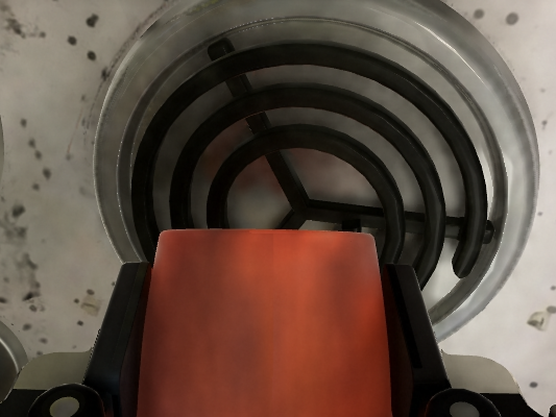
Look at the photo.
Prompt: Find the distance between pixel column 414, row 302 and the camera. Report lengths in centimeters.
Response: Looks like 13.1 cm.

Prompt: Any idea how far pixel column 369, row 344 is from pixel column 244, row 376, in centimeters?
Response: I get 2.6 cm.

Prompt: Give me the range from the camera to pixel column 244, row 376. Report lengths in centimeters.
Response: Around 11.6 cm.

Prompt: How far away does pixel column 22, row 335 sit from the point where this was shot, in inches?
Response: Around 9.9 in.

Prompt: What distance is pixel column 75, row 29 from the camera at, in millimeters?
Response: Roughly 187 mm from the viewpoint.

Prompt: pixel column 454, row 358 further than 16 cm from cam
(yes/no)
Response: No.

